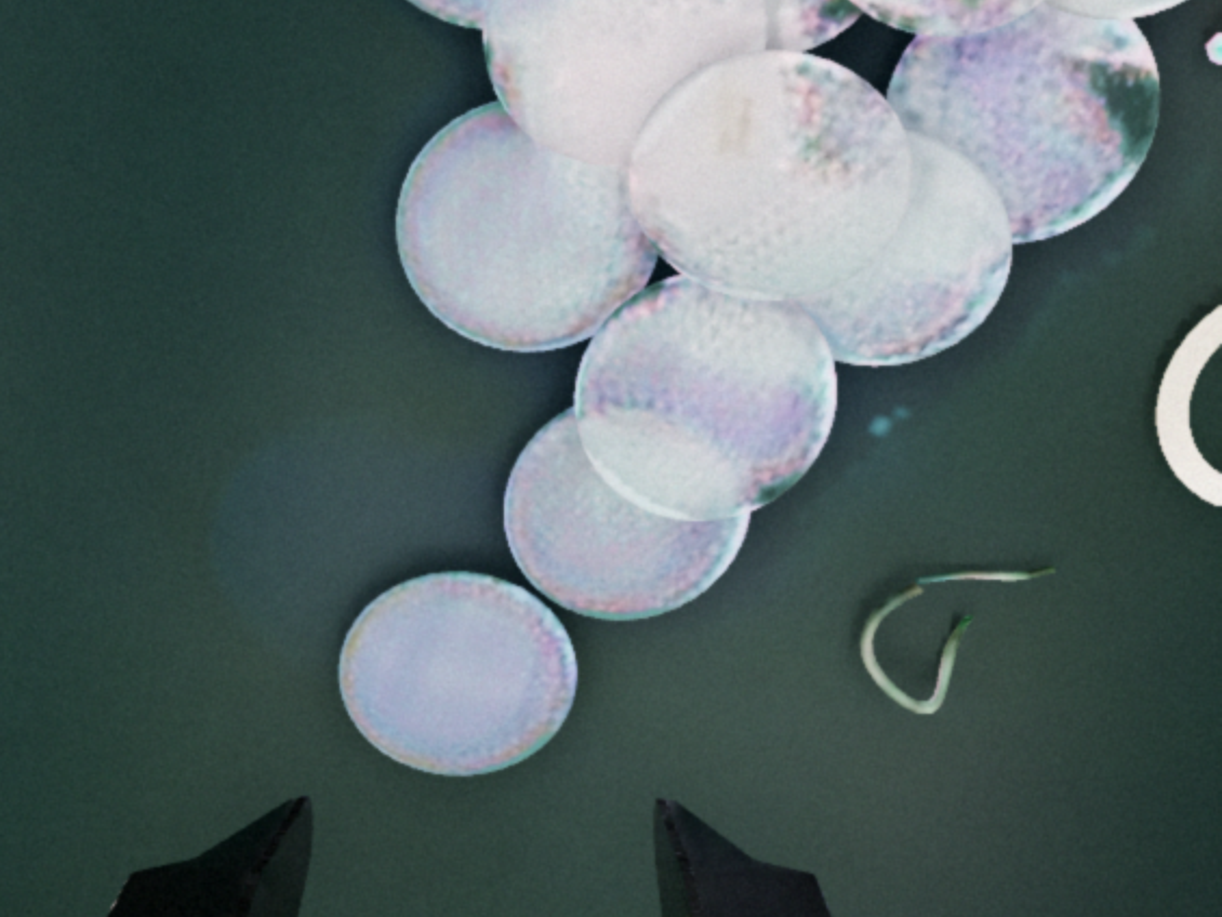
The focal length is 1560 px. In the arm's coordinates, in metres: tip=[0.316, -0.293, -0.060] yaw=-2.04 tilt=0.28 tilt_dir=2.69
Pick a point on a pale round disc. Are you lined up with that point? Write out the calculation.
Pale round disc: at (427, 708)
Where the gripper would land: (487, 709)
Error right in the picture ≈ -0.008 m
Error up in the picture ≈ 0.000 m
Picture right, in the arm's axes = (cos(yaw), sin(yaw)) = (cos(-2.04), sin(-2.04)) = (-0.452, -0.892)
Picture up, in the arm's axes = (-sin(yaw), cos(yaw)) = (0.892, -0.452)
Move = error right × picture right + error up × picture up = -0.008 × (-0.452, -0.892) + 0.000 × (0.892, -0.452) = (0.004, 0.007) m
New position = tip + move = (0.316, -0.293) + (0.004, 0.007) = (0.320, -0.286) m
Length of the move = √(0.004² + 0.007²) = 0.008 m
Lined up (within 0.02 m)? 0.008 < 0.02, so yes
